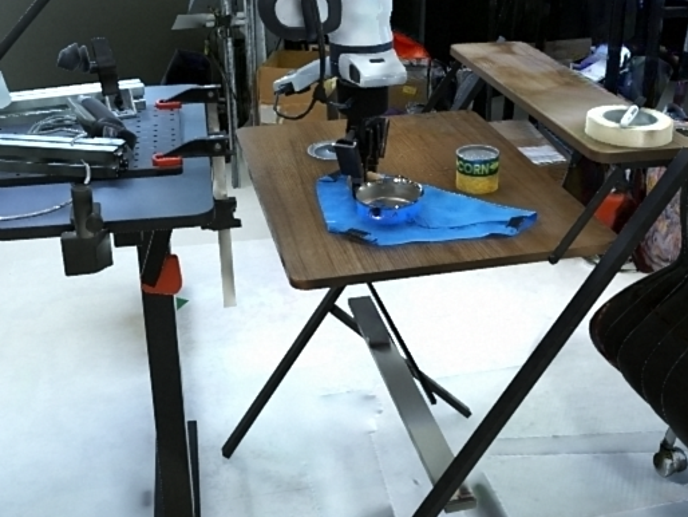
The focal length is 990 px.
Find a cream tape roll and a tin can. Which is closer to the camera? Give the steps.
Cream tape roll: pixel (598, 118), depth ≈ 132.0 cm
Tin can: pixel (483, 178), depth ≈ 146.9 cm
Compare the depths: 132.0 < 146.9
Closer: cream tape roll
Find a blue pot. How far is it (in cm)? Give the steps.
Position in the image: (403, 197)
Edges: (357, 209), (424, 190)
Span in the image = sqrt((424 - 357)^2 + (209 - 190)^2) = 70 px
Real span ≈ 9.7 cm
Distance = focal length * real span / span in the image = 990 * 9.7 / 70 = 137.2 cm
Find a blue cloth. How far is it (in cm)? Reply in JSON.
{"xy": [465, 224], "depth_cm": 136.0}
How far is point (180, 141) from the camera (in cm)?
144.7
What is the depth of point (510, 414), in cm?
133.3
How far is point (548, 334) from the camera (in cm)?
133.1
